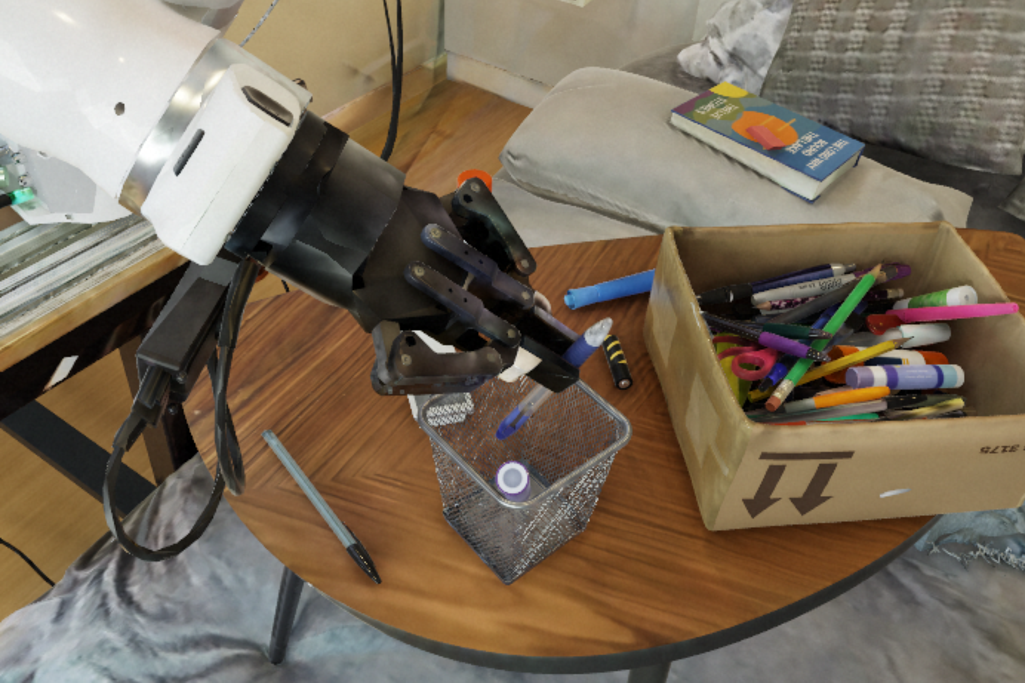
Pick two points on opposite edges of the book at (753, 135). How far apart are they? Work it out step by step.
True size ≈ 25.0 cm
Edge pixels: (682, 103), (841, 175)
Apparent size = √((841 − 682)² + (175 − 103)²) = 175 px
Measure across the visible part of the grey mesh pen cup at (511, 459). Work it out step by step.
True size ≈ 13.0 cm
Edge pixels: (442, 511), (600, 395)
Apparent size = √((600 − 442)² + (511 − 395)²) = 196 px
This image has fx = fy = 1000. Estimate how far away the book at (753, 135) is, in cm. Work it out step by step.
Distance = focal length × true size / apparent size = 1000 × 25.0 / 175 = 142.9 cm
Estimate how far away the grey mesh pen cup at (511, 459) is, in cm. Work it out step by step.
Distance = focal length × true size / apparent size = 1000 × 13.0 / 196 = 66.3 cm
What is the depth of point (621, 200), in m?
1.41
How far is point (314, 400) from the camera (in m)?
0.72
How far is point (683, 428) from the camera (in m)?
0.71
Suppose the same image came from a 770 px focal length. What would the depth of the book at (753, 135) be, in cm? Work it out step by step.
Distance = focal length × true size / apparent size = 770 × 25.0 / 175 = 110.0 cm
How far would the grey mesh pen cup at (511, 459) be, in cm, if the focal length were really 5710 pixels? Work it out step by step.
Distance = focal length × true size / apparent size = 5710 × 13.0 / 196 = 378.7 cm
